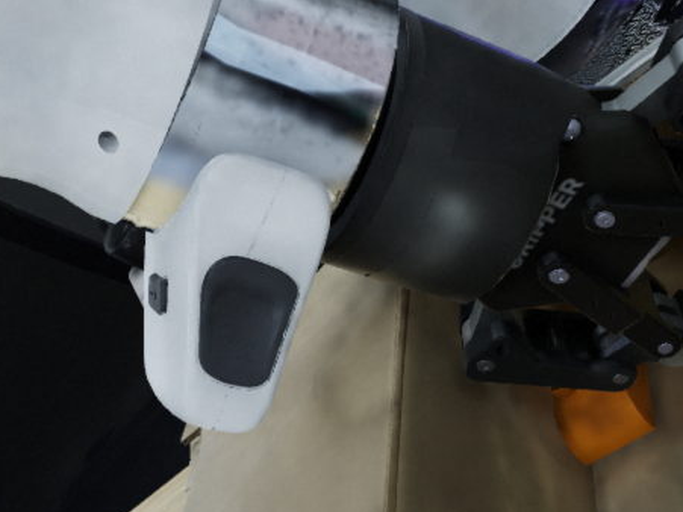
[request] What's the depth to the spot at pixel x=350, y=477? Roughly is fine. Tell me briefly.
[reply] Maybe 37 cm.
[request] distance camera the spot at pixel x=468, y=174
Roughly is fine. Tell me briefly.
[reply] I'd estimate 31 cm.
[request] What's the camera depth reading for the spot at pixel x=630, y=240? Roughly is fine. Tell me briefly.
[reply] The spot at pixel x=630, y=240 sits about 35 cm away.
